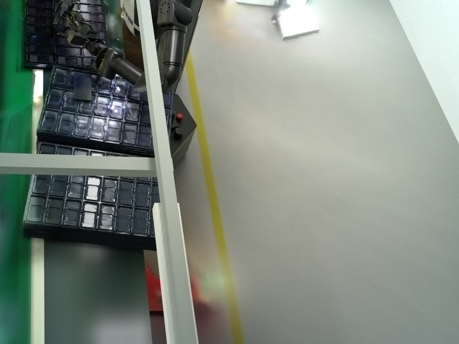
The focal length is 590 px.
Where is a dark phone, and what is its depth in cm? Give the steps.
Pixel: (83, 82)
Endpoints: (73, 86), (91, 87)
Apparent size = sqrt((91 - 73)^2 + (87 - 86)^2) = 18 px
Physical size ≈ 7.8 cm
Depth = focal length * physical size / apparent size = 590 * 7.8 / 18 = 255.7 cm
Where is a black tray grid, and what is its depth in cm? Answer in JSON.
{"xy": [71, 52], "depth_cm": 290.2}
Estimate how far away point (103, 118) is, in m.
2.555
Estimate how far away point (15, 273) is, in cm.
220.9
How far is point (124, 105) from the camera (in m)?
2.630
